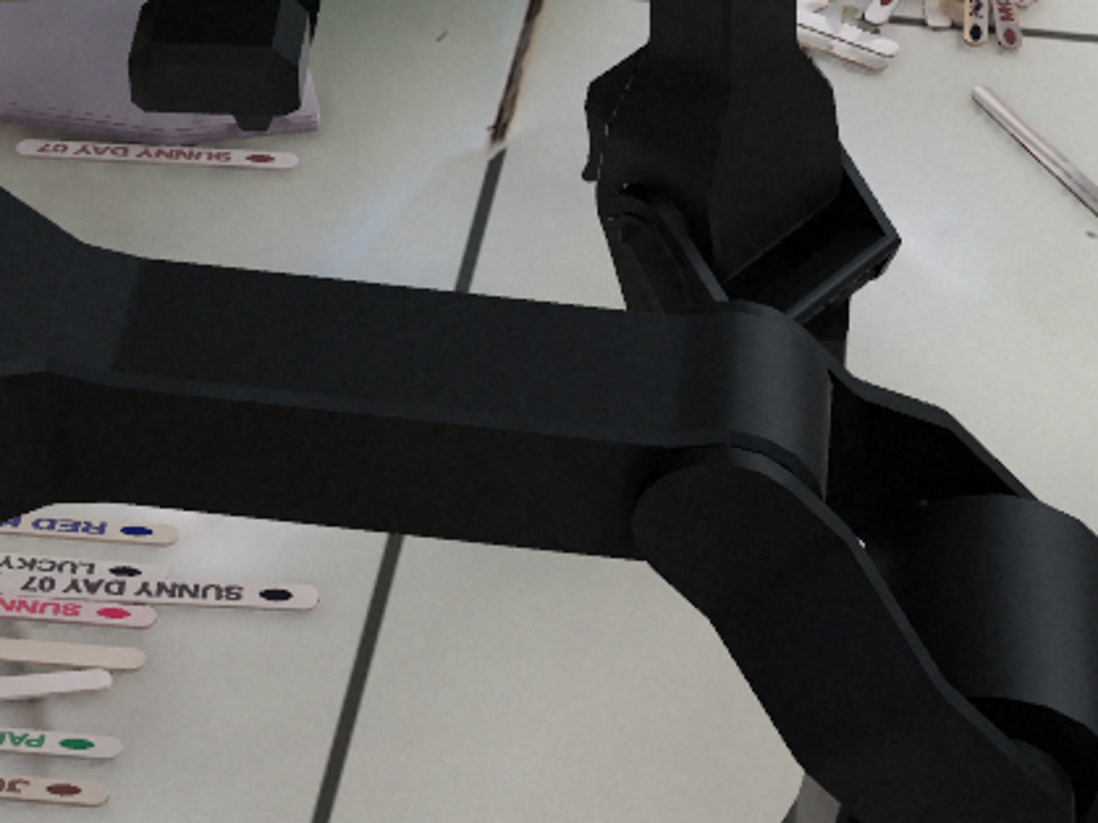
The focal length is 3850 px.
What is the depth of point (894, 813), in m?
0.77
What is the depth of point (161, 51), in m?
1.38
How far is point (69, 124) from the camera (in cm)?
154.2
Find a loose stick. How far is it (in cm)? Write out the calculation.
Pixel: (239, 163)
Endpoints: (16, 148), (298, 162)
Apparent size = sqrt((298 - 16)**2 + (162 - 148)**2) = 282 px
Actual size ~ 11.3 cm
Depth = focal length * actual size / apparent size = 3850 * 11.3 / 282 = 154.3 cm
